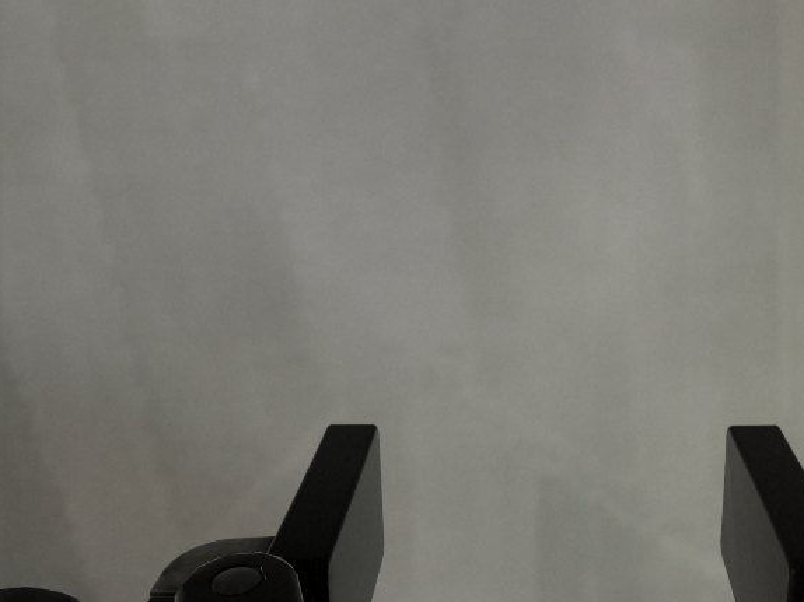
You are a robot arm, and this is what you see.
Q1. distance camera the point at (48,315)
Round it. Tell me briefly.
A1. About 10 inches from the camera.

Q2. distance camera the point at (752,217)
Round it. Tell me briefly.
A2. About 9 inches from the camera.

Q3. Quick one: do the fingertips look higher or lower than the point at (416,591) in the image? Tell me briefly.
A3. In the image, the fingertips appear higher than the point at (416,591).

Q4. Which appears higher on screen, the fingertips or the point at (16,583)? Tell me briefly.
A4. The fingertips are higher in the photo.

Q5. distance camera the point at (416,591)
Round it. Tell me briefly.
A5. About 11 inches from the camera.

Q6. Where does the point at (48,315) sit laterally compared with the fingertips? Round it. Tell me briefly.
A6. Estimate: 5 inches left.

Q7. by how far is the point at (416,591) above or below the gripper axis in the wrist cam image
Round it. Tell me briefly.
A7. 4 inches down in the tool frame.

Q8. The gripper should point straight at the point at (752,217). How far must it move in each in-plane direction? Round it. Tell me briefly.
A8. About 2 inches right and 1 inch up.

